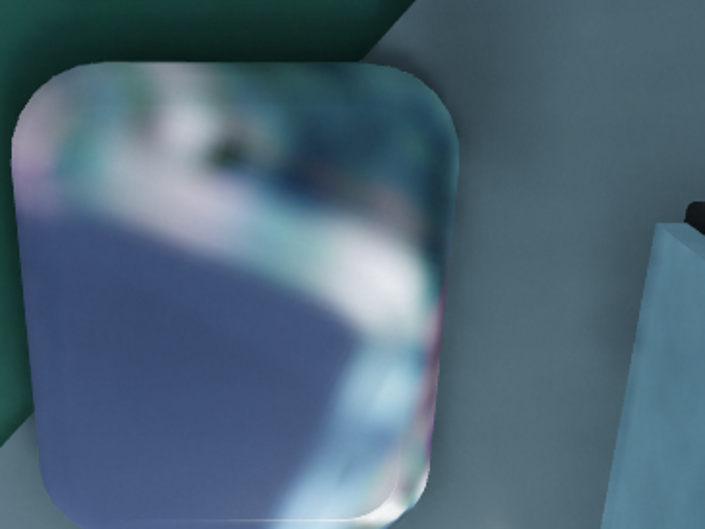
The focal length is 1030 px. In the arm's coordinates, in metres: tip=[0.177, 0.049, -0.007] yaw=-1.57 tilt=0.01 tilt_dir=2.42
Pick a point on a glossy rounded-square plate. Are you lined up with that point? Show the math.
Glossy rounded-square plate: at (225, 314)
Going straight down, the gripper lands at: (226, 301)
Gap right in the picture: about 0.000 m
Gap up in the picture: about -0.002 m
Picture right, in the arm's axes = (cos(yaw), sin(yaw)) = (cos(-1.57), sin(-1.57)) = (0.001, -1.000)
Picture up, in the arm's axes = (-sin(yaw), cos(yaw)) = (1.000, 0.001)
Move = gap right * picture right + gap up * picture up = 0.000 * (0.001, -1.000) + (-0.002) * (1.000, 0.001) = (-0.002, 0.000) m
Goal = tip + move = (0.177, 0.049) + (-0.002, 0.000) = (0.175, 0.049) m
Distance to move = sqrt((-0.002)^2 + 0.000^2) = 0.002 m
Lined up (within 0.02 m)? 0.002 < 0.02, so yes
